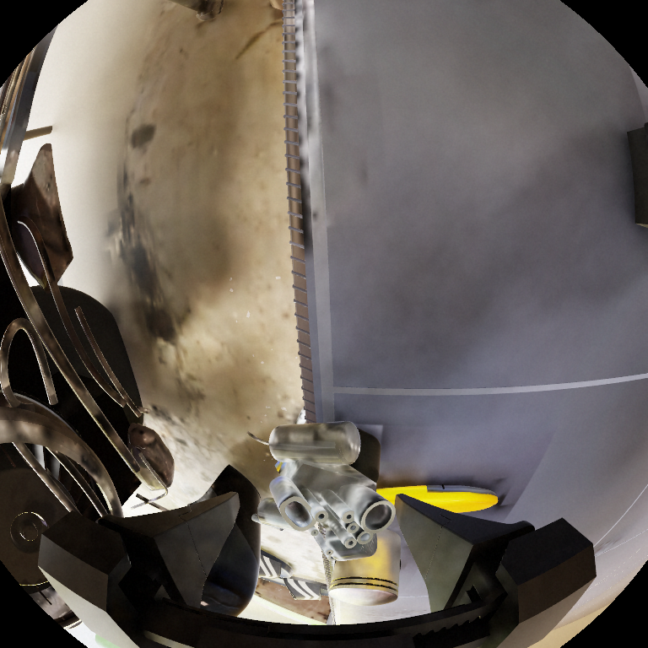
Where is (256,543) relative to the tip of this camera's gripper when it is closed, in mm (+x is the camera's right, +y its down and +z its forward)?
(-111, 281, 232)

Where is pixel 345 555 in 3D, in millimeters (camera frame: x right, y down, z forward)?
(11, 122, 109)

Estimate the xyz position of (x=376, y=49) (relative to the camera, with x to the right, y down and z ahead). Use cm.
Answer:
(2.6, -13.7, 8.7)

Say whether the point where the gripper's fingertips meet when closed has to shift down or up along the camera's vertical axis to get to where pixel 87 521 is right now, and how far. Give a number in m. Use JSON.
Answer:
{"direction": "up", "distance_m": 0.028}

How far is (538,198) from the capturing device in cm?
9.7

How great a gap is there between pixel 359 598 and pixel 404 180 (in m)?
0.281

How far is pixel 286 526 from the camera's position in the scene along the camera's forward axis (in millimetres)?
116

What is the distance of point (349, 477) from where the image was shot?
110mm

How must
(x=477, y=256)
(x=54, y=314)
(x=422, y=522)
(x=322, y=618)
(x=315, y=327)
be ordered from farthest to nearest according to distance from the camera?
(x=322, y=618) > (x=54, y=314) > (x=315, y=327) > (x=477, y=256) > (x=422, y=522)

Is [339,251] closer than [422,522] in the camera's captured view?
No

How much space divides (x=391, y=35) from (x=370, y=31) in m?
0.011

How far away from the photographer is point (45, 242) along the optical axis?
0.150 metres

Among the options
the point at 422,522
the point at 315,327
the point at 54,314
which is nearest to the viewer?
the point at 422,522

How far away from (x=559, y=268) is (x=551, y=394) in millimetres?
78

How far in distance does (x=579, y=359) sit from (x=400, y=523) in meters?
0.141

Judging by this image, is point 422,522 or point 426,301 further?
point 426,301

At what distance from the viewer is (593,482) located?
13.9 cm

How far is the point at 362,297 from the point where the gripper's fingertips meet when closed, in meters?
0.112

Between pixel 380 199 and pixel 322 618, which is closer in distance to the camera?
pixel 380 199

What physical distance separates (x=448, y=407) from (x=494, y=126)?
0.497 feet

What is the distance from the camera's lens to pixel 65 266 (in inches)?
7.05

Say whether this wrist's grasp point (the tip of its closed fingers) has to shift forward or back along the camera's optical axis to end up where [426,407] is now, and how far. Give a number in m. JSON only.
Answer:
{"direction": "forward", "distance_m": 0.018}

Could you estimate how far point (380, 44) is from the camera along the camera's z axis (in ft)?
0.281

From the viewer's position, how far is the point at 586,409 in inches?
4.84

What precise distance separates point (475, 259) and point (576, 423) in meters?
0.147

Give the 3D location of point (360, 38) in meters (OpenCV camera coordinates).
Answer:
(0.019, -0.146, 0.086)

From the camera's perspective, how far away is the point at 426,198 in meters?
0.111
